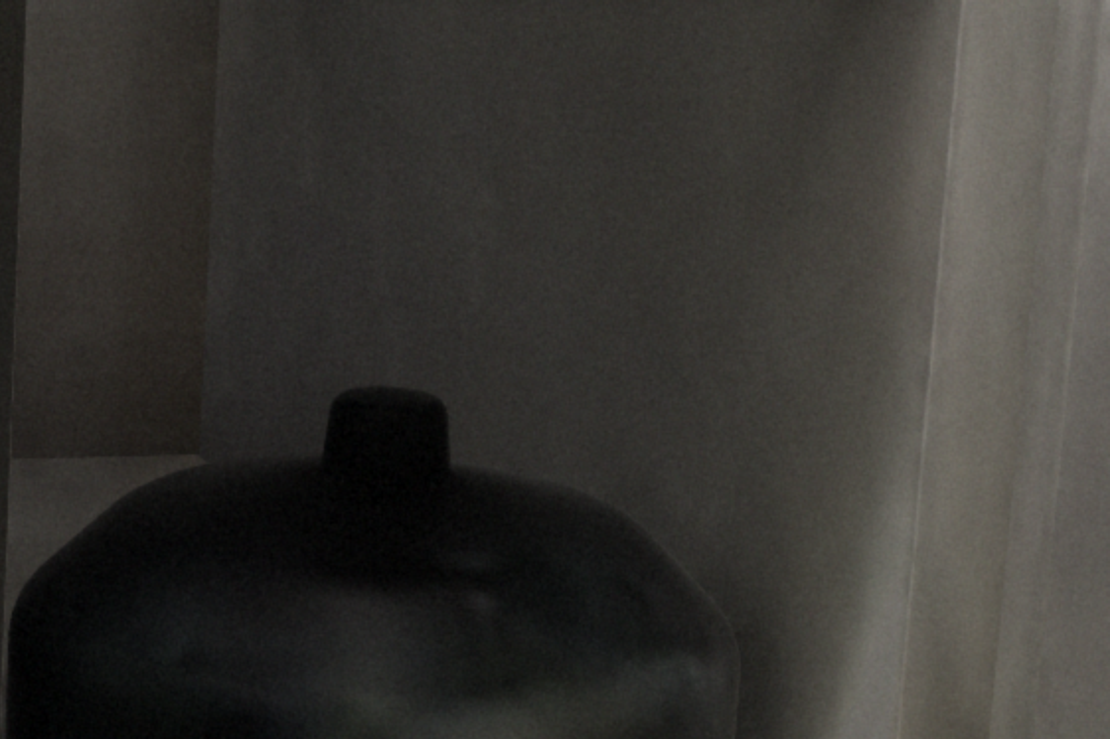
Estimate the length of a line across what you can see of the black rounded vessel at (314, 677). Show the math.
Actual size ≈ 19.8 cm
Edges: (8, 665), (738, 694)
Size in pixels = √((738 − 8)² + (694 − 665)²) = 731 px
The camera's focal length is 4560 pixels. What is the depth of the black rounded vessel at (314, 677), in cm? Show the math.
Distance from the camera = focal length × actual size / size in pixels = 4560 × 19.8 / 731 = 123.5 cm
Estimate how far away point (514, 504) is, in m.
1.250
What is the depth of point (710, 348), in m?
1.313
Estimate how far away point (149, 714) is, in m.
1.193
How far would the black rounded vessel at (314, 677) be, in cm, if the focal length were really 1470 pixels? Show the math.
Distance from the camera = focal length × actual size / size in pixels = 1470 × 19.8 / 731 = 39.8 cm
